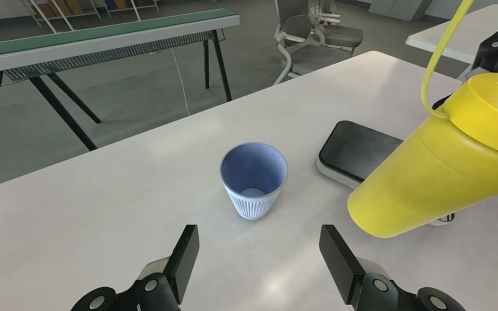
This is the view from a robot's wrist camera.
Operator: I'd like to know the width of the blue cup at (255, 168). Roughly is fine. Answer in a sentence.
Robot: I'd put it at 3 inches.
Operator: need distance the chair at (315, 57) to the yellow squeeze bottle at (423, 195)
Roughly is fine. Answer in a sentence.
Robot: That's roughly 59 inches.
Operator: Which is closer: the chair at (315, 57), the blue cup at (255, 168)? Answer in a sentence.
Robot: The nearer one is the blue cup.
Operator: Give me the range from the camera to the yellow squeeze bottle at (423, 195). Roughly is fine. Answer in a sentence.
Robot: It's about 5 inches away.
